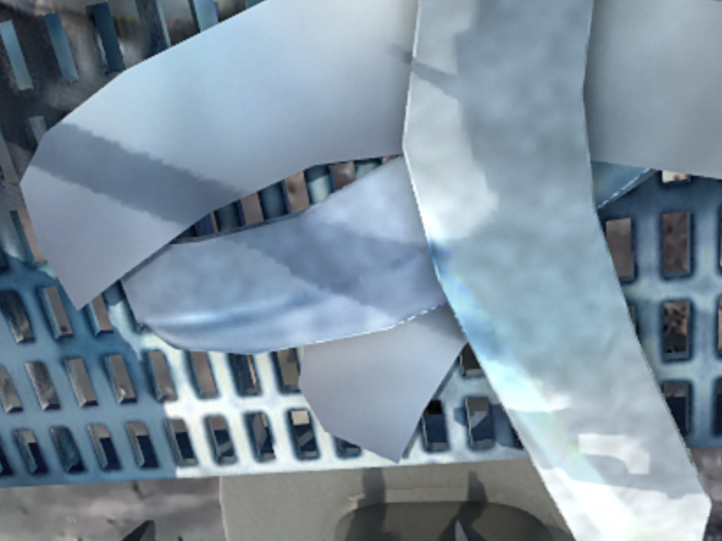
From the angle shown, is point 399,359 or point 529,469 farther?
point 529,469

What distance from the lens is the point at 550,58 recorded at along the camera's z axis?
0.776 feet

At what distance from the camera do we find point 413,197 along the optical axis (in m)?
0.271

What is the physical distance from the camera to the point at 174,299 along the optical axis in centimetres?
30.0

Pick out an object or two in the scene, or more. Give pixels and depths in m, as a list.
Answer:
- bent metal blade (506,115): 0.246 m

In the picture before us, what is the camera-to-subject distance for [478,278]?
0.903ft

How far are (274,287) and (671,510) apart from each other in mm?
195

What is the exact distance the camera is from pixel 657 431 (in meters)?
0.300

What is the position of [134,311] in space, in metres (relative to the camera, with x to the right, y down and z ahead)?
(-0.095, 0.017, 0.304)

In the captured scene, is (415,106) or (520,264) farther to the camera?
(520,264)

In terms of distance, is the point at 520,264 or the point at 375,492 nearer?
the point at 520,264

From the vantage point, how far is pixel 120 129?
27.0cm

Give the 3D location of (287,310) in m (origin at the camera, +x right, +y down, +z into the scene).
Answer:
(-0.030, 0.016, 0.295)

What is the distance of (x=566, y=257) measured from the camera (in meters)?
0.268

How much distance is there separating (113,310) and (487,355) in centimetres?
16.0

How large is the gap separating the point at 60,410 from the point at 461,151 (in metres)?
0.223

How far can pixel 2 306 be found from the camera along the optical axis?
1.056 feet

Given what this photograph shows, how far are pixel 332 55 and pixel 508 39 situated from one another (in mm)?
58
